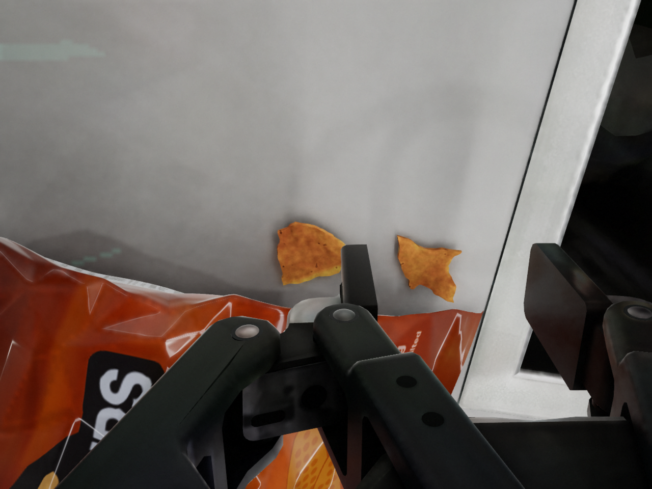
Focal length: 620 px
Operator: to reach the spot at 44,126 the gripper should move how much each direction in its frame
Answer in a sentence.
Robot: Go 11.7 centimeters to the left, 3.3 centimeters up and 3.5 centimeters forward.
Operator: to reach the spot at 502,344 the gripper should move how much each direction in its frame
Answer in a sentence.
Robot: Go 2.9 centimeters to the right, 4.2 centimeters down and 3.4 centimeters forward.
Operator: to reach the spot at 391,210 the gripper should move how much each direction in its frame
Answer in a sentence.
Robot: Go 1.1 centimeters to the left, 0.6 centimeters up and 3.5 centimeters forward.
Operator: Forward distance along the tool axis, fingertips to the orange chip near 427,274? Tell me briefly.
Robot: 3.3 centimeters in the pointing direction.
